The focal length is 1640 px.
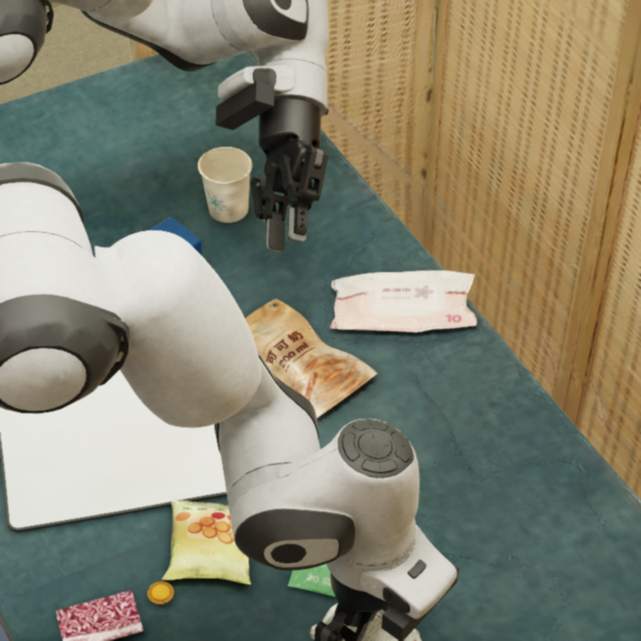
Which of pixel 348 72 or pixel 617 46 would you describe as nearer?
pixel 617 46

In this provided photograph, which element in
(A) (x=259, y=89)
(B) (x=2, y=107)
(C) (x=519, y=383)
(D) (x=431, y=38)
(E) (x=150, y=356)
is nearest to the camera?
(E) (x=150, y=356)

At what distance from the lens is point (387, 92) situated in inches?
106.72

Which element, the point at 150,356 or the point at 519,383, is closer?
the point at 150,356

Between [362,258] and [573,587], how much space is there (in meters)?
0.568

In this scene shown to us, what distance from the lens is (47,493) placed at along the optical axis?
1.911 metres

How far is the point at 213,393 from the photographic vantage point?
1321 millimetres

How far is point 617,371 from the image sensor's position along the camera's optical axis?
2482mm

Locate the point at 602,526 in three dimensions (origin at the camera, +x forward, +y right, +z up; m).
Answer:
(1.889, 0.325, -0.237)

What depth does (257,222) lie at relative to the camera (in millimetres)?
2232

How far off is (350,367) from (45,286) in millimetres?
878

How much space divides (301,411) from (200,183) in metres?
0.781

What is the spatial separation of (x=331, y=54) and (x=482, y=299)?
0.512 metres

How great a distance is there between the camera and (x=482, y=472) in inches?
76.42

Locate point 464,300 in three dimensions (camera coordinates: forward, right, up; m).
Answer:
(2.122, 0.187, 0.027)

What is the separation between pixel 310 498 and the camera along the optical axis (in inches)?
58.49

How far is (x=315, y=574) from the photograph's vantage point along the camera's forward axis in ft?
6.021
